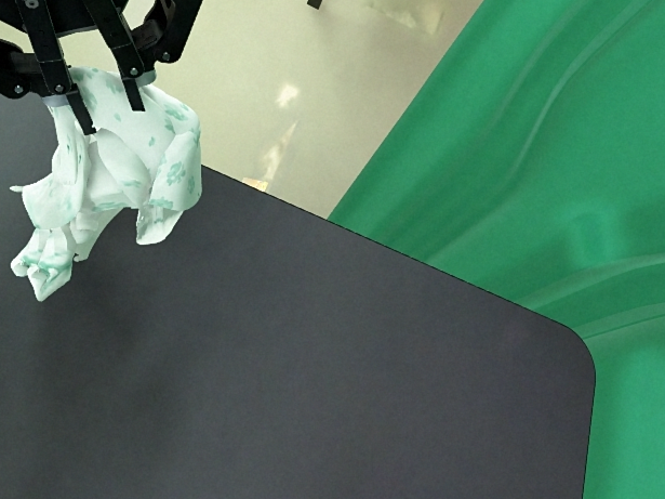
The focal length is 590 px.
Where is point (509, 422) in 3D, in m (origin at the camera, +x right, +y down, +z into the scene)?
(0.182, 0.177, 0.595)

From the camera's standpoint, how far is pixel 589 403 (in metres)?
0.630

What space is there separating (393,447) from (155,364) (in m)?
0.231

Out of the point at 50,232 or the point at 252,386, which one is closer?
the point at 50,232

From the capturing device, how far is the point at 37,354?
49.3cm

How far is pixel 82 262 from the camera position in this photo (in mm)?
528

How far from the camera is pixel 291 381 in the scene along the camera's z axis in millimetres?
546

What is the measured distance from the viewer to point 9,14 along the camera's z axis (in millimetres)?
263

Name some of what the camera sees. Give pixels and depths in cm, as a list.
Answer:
- white cloth (101,167): 36.0 cm

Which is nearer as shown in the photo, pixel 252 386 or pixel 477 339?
pixel 252 386

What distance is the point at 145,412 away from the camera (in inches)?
19.73

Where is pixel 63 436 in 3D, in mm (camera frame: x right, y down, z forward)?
(-216, 150, 478)

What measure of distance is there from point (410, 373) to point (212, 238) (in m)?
0.236

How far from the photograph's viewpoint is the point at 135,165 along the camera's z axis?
1.189 feet

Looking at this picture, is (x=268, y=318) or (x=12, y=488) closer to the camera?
(x=12, y=488)

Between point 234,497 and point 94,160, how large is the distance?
304 mm

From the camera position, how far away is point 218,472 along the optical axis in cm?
50.2

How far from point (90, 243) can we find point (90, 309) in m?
0.085
